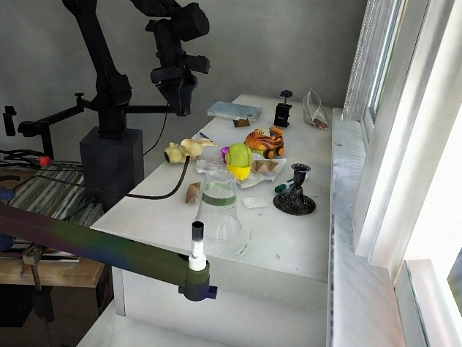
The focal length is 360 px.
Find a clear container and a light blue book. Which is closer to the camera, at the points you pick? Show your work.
Clear container: pixel (224, 225), depth ≈ 63.6 cm
Light blue book: pixel (240, 110), depth ≈ 133.2 cm
Compare the depths: 63.6 < 133.2
Answer: clear container
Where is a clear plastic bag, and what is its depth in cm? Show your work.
Position in the image: (322, 118)
Edges: (305, 96), (321, 129)
Size in pixels = √((321 - 305)² + (129 - 96)²) = 37 px
True size ≈ 13.4 cm
Distance from the camera = focal length · true size / size in pixels = 360 · 13.4 / 37 = 130.4 cm
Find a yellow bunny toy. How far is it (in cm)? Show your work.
Position in the image: (172, 150)
Edges: (164, 155), (216, 144)
Size in pixels = √((216 - 164)² + (155 - 144)²) = 53 px
True size ≈ 13.6 cm
Distance from the camera = focal length · true size / size in pixels = 360 · 13.6 / 53 = 92.4 cm
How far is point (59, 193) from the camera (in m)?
1.114
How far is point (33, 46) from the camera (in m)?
1.765
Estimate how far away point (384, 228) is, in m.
0.477
